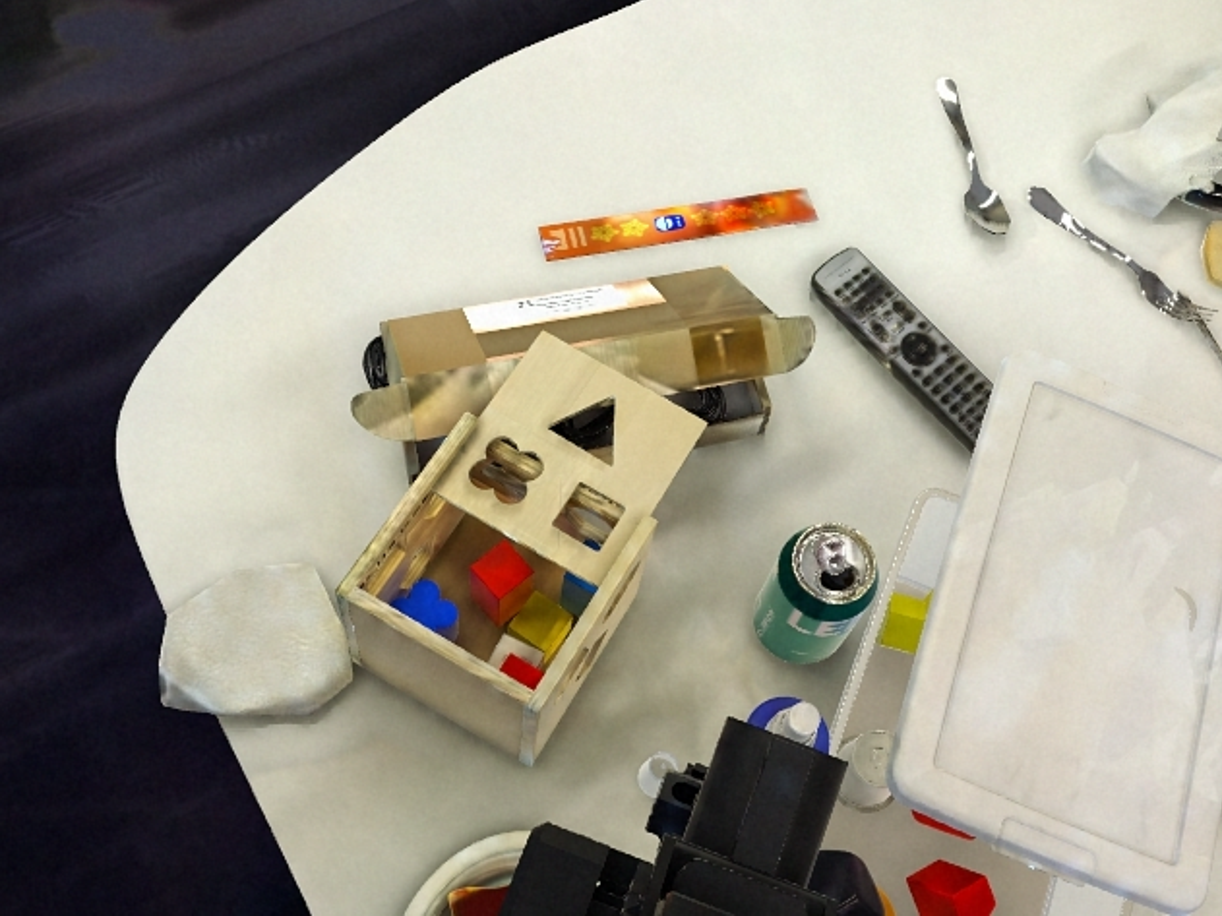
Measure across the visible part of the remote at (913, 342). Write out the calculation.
True size ≈ 5.3 cm
Endpoints: (886, 369), (933, 323)
Apparent size = √((933 - 886)² + (369 - 323)²) = 66 px
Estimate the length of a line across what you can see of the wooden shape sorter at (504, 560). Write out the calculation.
True size ≈ 24.1 cm
Endpoints: (419, 701), (619, 373)
Apparent size = √((619 - 419)² + (701 - 373)²) = 384 px
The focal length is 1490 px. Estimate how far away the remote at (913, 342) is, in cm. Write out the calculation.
Distance = focal length × true size / apparent size = 1490 × 5.3 / 66 = 119.7 cm
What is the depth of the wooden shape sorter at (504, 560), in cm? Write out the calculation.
Distance = focal length × true size / apparent size = 1490 × 24.1 / 384 = 93.5 cm
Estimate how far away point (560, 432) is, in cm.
102.8
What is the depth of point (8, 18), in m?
2.051
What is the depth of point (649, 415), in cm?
94.9
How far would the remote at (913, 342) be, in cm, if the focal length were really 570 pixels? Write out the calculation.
Distance = focal length × true size / apparent size = 570 × 5.3 / 66 = 45.8 cm
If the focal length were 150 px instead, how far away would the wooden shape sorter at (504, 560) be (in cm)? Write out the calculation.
Distance = focal length × true size / apparent size = 150 × 24.1 / 384 = 9.4 cm
